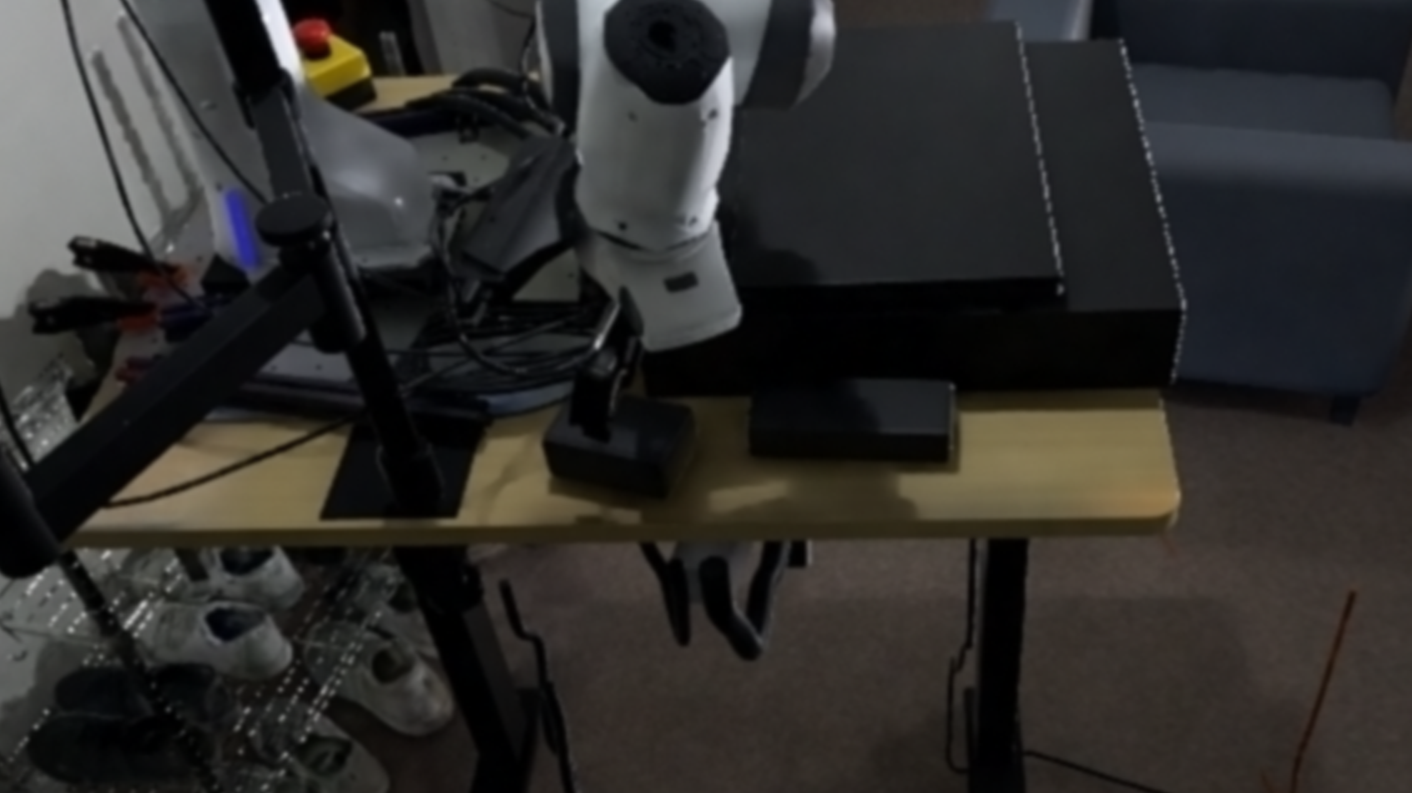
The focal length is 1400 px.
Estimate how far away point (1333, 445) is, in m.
2.624
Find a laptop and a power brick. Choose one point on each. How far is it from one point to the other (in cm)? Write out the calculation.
Laptop: pixel (839, 220), depth ≈ 113.9 cm
Power brick: pixel (889, 417), depth ≈ 108.7 cm
Difference across the image ≈ 16.8 cm
Depth difference = 113.9 − 108.7 = 5.2 cm
Straight-line distance = √(difference across the image² + depth difference²) = √(16.8² + 5.2²) = 17.6 cm
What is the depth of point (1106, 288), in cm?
110.4
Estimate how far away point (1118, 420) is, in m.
1.121
